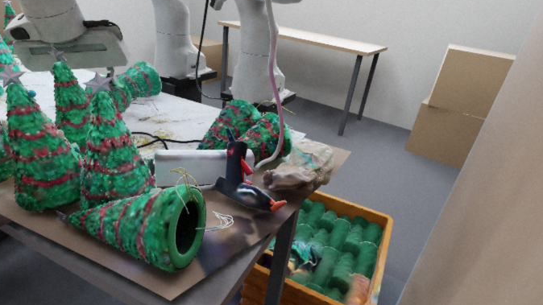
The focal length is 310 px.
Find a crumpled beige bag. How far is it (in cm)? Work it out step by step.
Pixel: (307, 154)
Edge pixels: (289, 156), (332, 169)
Span in the image = sqrt((332 - 289)^2 + (169 - 156)^2) = 45 px
Physical span: about 8.9 cm
Depth = focal length * physical span / span in the image = 310 * 8.9 / 45 = 61.3 cm
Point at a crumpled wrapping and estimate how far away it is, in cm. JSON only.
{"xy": [288, 177], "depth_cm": 52.8}
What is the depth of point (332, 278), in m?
1.019
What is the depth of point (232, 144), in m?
0.525
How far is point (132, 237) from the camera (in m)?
0.351
